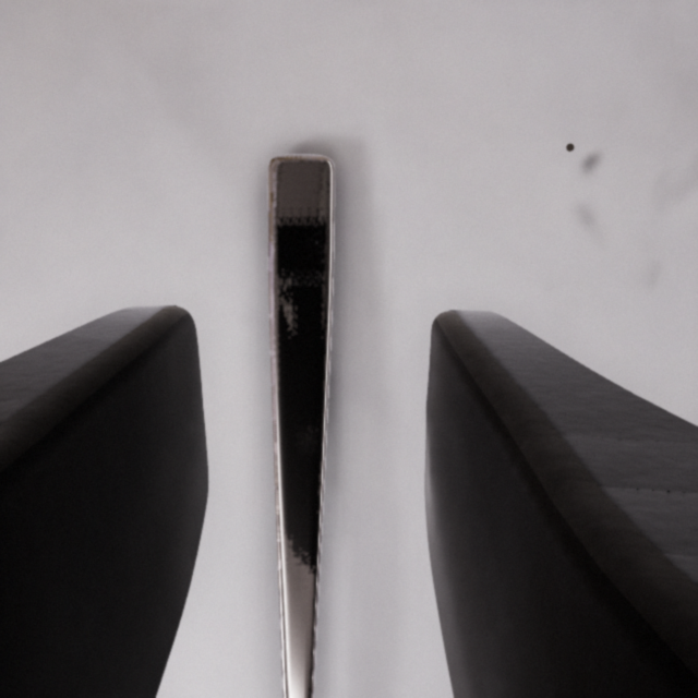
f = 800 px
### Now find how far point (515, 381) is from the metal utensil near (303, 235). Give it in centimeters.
6.9 cm

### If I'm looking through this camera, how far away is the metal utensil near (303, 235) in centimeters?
11.6 cm

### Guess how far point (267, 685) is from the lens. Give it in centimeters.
12.9 cm

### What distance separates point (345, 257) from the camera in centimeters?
12.1 cm

